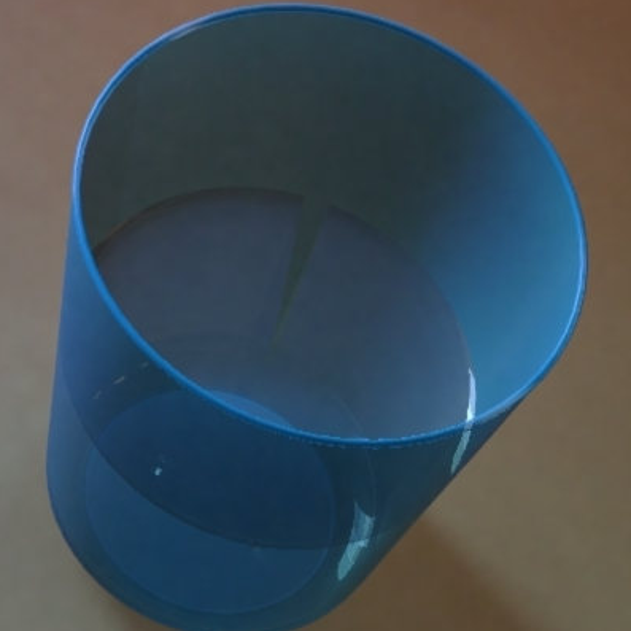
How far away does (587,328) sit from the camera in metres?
0.687

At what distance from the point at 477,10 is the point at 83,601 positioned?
147mm

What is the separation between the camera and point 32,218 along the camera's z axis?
672mm

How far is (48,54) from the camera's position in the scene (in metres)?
0.691

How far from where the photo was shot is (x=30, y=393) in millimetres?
654

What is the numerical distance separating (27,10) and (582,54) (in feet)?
0.332

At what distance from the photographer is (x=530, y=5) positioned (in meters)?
0.723

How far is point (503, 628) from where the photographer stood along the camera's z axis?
0.651 m

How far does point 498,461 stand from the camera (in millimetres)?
668

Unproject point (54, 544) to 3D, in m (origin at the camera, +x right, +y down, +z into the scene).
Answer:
(-0.042, 0.037, 0.639)

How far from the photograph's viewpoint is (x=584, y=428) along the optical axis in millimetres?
676

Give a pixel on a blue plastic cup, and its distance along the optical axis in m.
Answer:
(415,251), 0.631 m

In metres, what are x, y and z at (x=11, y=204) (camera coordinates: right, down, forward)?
(-0.051, -0.019, 0.673)

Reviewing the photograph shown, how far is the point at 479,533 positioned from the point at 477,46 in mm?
101

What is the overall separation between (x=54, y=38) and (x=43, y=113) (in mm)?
16
